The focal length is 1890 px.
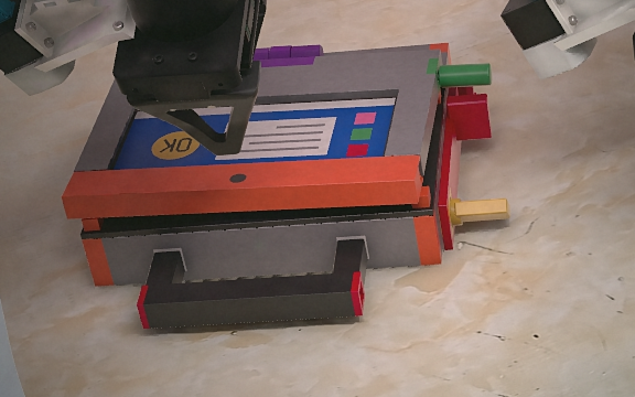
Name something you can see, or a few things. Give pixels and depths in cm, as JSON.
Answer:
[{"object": "lid", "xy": [282, 79], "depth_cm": 117.8}, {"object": "handle", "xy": [291, 294], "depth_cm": 106.1}, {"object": "red rectangular panel", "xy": [474, 119], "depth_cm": 116.6}]

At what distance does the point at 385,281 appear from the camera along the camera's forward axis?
3.605 ft

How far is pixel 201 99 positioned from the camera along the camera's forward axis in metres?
0.966

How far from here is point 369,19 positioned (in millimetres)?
1355

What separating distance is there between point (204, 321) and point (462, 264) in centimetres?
15.4

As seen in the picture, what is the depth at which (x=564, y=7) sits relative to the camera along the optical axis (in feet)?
3.360

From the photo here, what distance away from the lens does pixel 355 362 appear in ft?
3.423

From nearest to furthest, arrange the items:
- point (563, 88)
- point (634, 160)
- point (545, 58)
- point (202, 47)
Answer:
point (202, 47) < point (545, 58) < point (634, 160) < point (563, 88)

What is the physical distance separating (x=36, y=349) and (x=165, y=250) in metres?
0.094

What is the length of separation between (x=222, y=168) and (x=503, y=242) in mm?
171

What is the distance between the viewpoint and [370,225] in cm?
109.0

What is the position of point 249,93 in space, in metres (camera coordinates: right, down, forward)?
(-0.035, -0.054, 0.974)

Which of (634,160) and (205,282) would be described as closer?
(205,282)

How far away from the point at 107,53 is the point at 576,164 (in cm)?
38.7

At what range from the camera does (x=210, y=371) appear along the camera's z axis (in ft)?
3.471

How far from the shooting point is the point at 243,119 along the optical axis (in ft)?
3.316

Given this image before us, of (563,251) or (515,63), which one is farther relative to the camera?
(515,63)

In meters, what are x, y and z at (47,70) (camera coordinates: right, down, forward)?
(-0.143, -0.068, 1.005)
